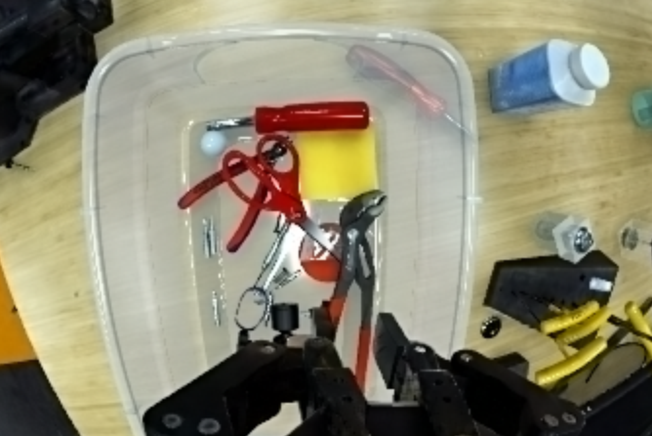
* **claw alignment to point (200, 192):** left by 12.4 centimetres, then up by 5.4 centimetres
* **claw alignment to point (516, 104):** right by 19.3 centimetres, then up by 15.4 centimetres
* **TCP approach distance the yellow sticky notes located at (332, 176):** 18.5 centimetres
* **forward reach from the fingertips to point (330, 264):** 18.4 centimetres
* **distance camera to point (516, 104):** 28.0 centimetres
* **forward TCP travel left to point (200, 192):** 18.1 centimetres
